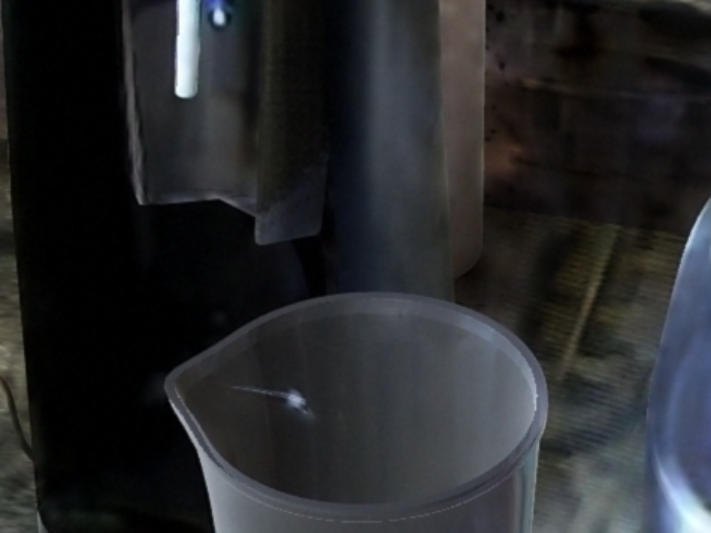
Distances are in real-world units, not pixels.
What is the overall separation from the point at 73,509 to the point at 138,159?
0.155 metres

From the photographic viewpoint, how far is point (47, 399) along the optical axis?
118.2 cm

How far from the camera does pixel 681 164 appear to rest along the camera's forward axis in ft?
4.404

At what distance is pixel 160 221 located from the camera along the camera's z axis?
1179 mm

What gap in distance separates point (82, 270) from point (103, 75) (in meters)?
0.075

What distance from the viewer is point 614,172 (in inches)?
53.29

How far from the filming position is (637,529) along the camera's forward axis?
3.985ft

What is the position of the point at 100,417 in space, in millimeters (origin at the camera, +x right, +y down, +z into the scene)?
(-90, 53, 1212)

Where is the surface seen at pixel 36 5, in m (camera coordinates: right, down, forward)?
(-0.103, -0.084, 1.102)

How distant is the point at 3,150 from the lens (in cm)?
142.6

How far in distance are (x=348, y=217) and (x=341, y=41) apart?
6.5 cm

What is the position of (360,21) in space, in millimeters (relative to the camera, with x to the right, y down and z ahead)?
(2, -76, 1065)

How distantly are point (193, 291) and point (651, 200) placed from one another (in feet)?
0.777

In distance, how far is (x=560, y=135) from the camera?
135.1cm

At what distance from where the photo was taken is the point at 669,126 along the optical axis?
1333mm

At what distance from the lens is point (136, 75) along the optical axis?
1089mm
